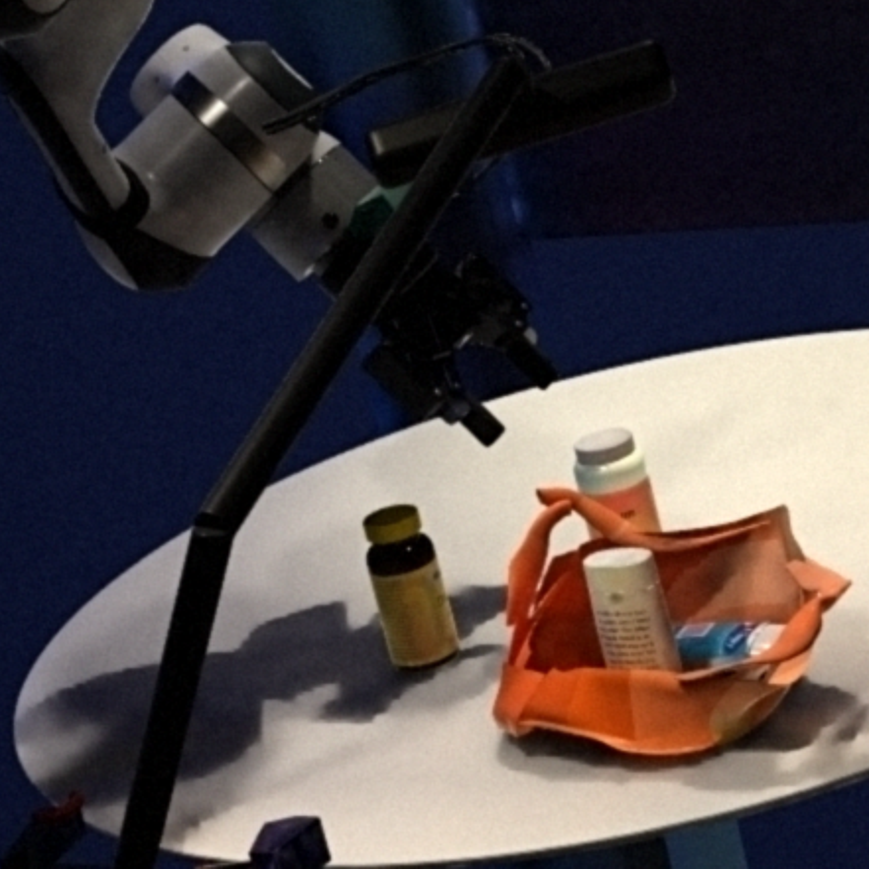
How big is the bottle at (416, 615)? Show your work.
Real size ≈ 9.2 cm
Edge pixels: (397, 542), (430, 669)
Apparent size = √((430 - 397)² + (669 - 542)²) = 131 px
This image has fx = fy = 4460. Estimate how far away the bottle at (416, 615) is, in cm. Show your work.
Distance = focal length × real size / apparent size = 4460 × 9.2 / 131 = 313.2 cm
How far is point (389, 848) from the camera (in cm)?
278.1
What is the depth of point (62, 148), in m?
2.852
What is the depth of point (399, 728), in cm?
296.4
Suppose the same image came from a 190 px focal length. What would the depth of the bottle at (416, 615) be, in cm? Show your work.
Distance = focal length × real size / apparent size = 190 × 9.2 / 131 = 13.3 cm
